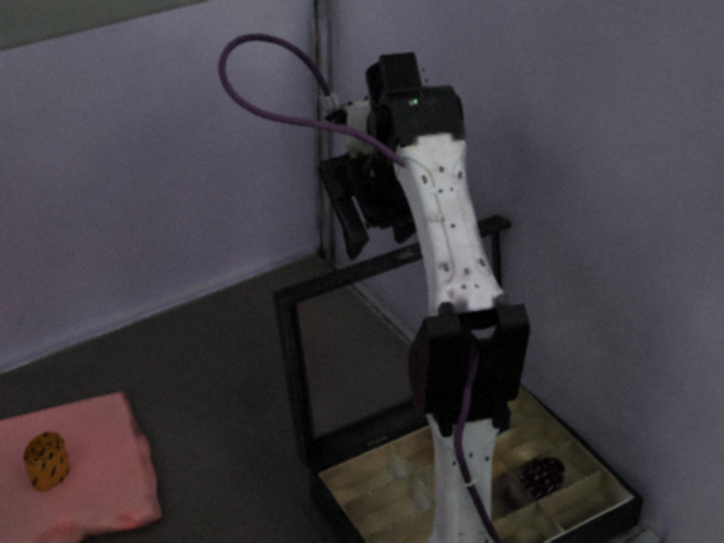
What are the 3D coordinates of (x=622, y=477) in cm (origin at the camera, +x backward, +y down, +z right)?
(-129.1, 26.2, 33.2)

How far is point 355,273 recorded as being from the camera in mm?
1220

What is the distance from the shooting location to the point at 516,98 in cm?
120.8

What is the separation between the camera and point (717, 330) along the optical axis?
1060 mm

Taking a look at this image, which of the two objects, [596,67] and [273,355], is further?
[273,355]

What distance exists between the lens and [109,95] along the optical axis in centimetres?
141.9

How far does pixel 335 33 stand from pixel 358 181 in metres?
0.471

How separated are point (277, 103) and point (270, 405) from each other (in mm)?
474

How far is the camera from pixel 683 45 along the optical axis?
0.968 metres

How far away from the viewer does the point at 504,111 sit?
1237mm

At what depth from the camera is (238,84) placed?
5.022ft

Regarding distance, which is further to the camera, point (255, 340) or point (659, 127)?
point (255, 340)

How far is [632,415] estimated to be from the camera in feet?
4.035

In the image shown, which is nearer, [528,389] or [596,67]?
[596,67]

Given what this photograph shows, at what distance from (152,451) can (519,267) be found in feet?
1.824

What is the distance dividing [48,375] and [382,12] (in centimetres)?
71.8

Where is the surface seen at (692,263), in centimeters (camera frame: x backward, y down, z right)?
(-105.8, -0.8, 34.4)
